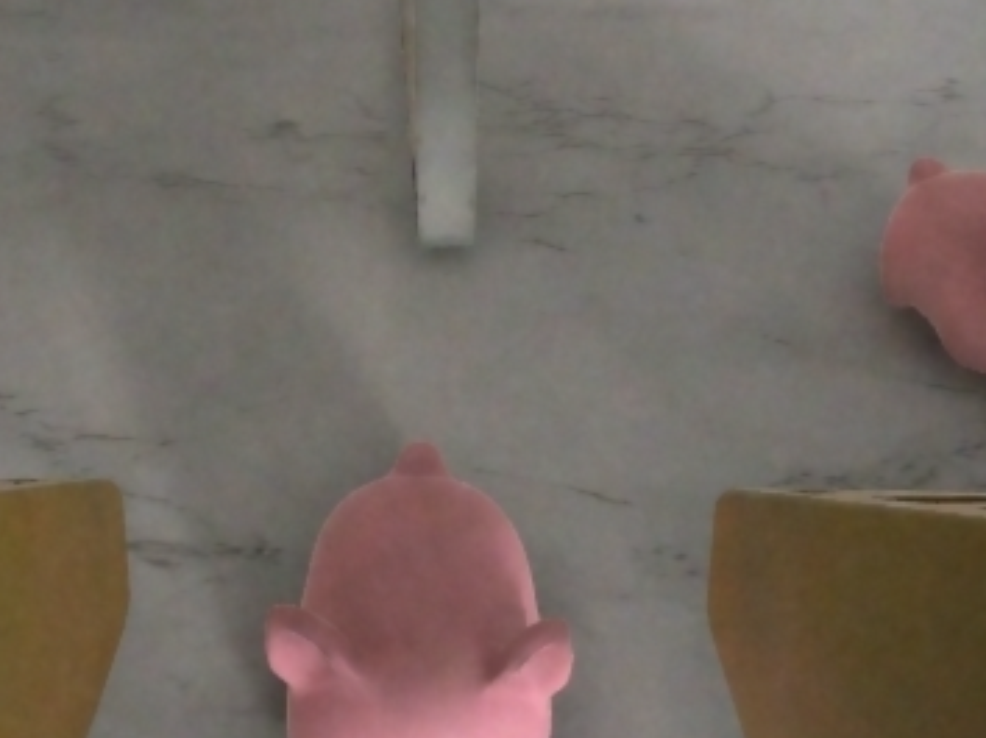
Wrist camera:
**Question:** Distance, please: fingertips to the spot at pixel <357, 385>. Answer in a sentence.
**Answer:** I'd put it at 8.2 cm.

